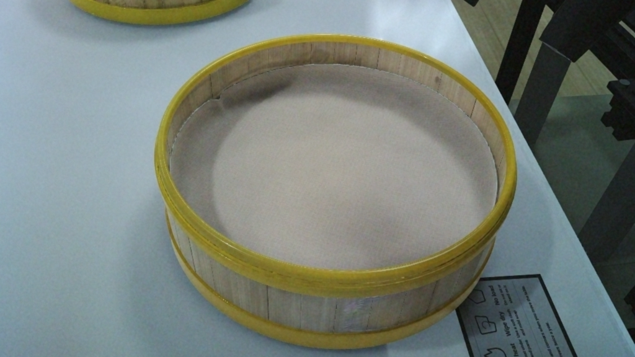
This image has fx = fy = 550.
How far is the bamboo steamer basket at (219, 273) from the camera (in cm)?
29.0
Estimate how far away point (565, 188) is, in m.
0.998
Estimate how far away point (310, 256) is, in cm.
31.0
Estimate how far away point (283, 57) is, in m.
0.403
